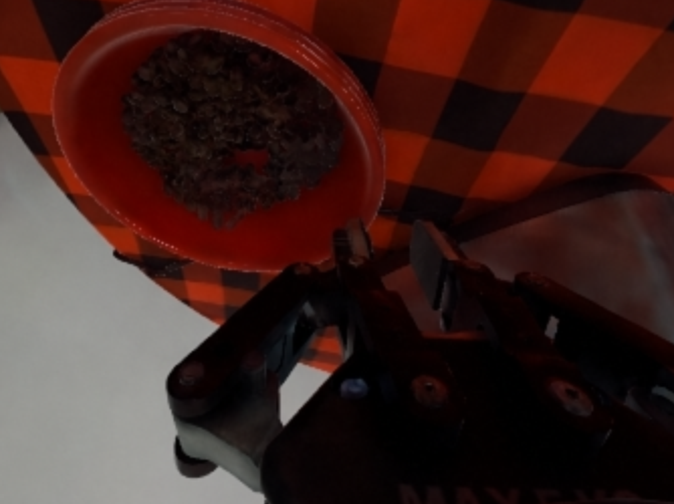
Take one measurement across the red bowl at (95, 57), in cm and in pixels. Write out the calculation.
Real span ≈ 15.2 cm
Edge pixels: (62, 61), (375, 217)
Span in pixels = √((375 − 62)² + (217 − 61)²) = 350 px
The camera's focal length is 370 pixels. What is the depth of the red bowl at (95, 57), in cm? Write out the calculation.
Depth = focal length × real span / span in pixels = 370 × 15.2 / 350 = 16.1 cm
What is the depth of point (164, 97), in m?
0.190
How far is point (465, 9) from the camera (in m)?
0.177
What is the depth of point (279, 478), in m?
0.062
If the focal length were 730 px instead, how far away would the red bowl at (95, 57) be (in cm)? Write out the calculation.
Depth = focal length × real span / span in pixels = 730 × 15.2 / 350 = 31.7 cm
